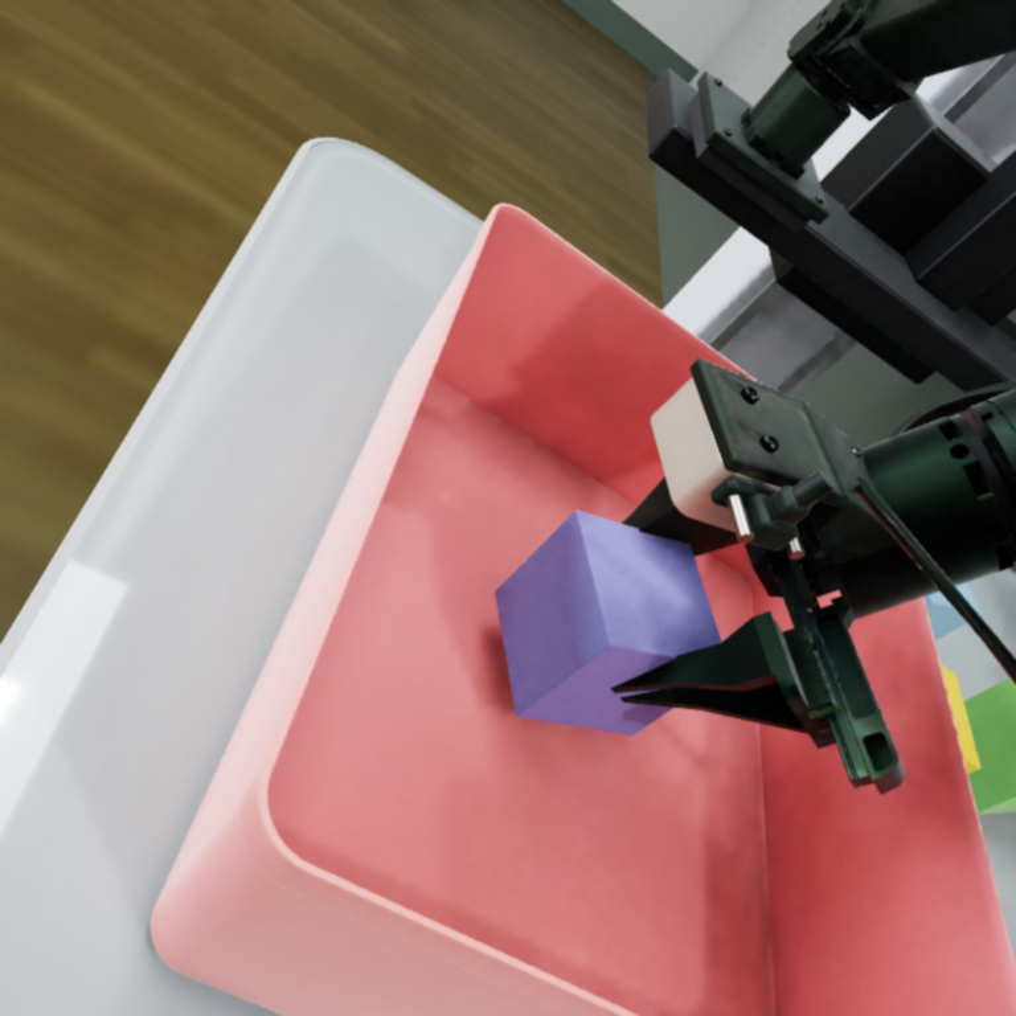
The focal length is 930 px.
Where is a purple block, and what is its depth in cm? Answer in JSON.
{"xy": [585, 601], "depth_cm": 33.5}
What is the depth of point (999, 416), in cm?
30.6
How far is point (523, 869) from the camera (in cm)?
33.6
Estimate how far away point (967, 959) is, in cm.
31.4
